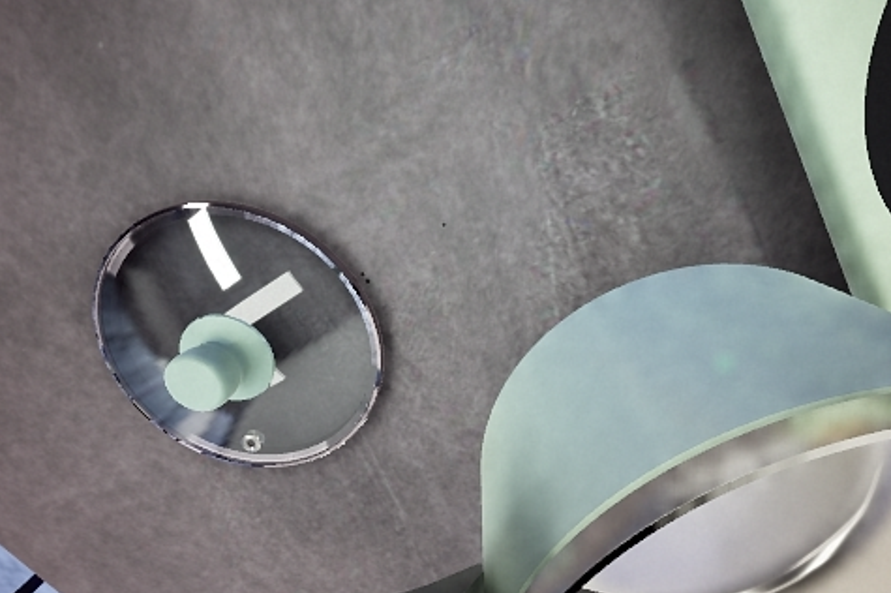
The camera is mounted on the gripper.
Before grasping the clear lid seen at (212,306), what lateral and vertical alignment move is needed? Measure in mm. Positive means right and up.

(-138, 86)

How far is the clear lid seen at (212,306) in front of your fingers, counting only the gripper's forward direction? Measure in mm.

89

